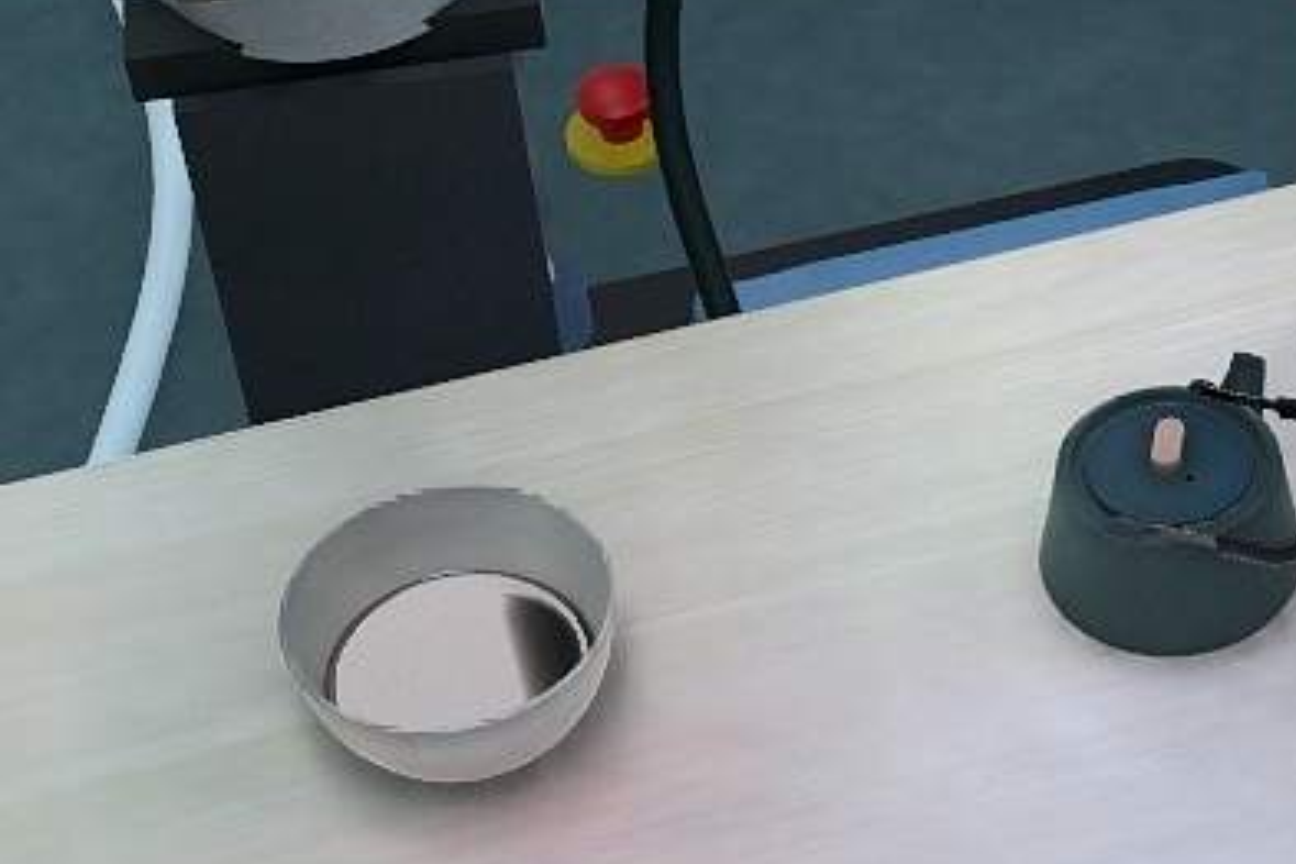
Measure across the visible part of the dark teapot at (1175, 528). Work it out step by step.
True span ≈ 12.3 cm
Edge pixels: (1115, 649), (1261, 356)
Span in pixels = sqrt((1261 - 1115)^2 + (649 - 356)^2) = 327 px
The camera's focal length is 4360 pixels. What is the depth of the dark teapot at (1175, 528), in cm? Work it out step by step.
Distance from the camera = focal length * true span / span in pixels = 4360 * 12.3 / 327 = 164.0 cm
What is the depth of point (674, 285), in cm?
252.6
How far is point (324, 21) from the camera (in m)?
1.769
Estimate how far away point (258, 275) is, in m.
1.857
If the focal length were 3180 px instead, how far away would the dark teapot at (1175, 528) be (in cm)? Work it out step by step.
Distance from the camera = focal length * true span / span in pixels = 3180 * 12.3 / 327 = 119.6 cm
